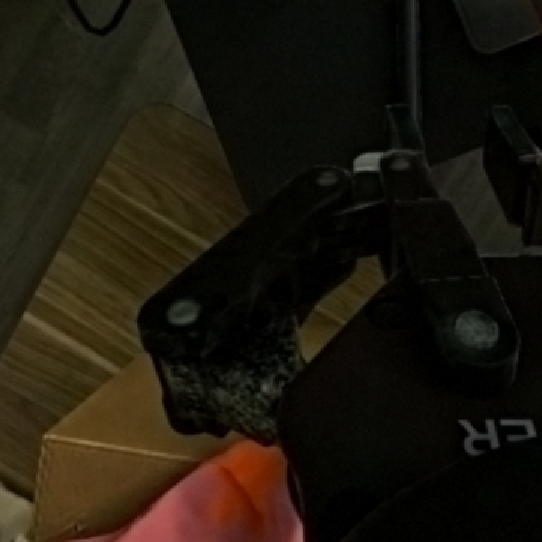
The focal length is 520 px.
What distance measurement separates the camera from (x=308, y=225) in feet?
0.363

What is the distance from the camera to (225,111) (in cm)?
27.8

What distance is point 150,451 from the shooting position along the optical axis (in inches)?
13.20

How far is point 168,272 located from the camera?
594 millimetres

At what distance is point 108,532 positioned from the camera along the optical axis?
349 mm

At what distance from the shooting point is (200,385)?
3.70 inches

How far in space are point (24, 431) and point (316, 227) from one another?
639mm

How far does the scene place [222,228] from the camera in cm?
57.2

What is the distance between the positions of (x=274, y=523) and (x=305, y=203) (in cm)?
20.3

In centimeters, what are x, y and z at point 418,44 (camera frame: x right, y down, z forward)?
(7.5, -11.6, 24.1)

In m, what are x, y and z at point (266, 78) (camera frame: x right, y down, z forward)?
(-0.002, -0.105, 0.269)

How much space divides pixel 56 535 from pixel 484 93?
34.6cm

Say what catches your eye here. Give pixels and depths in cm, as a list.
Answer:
- pen [407,69]: 24.3 cm

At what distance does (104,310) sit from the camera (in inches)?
24.30
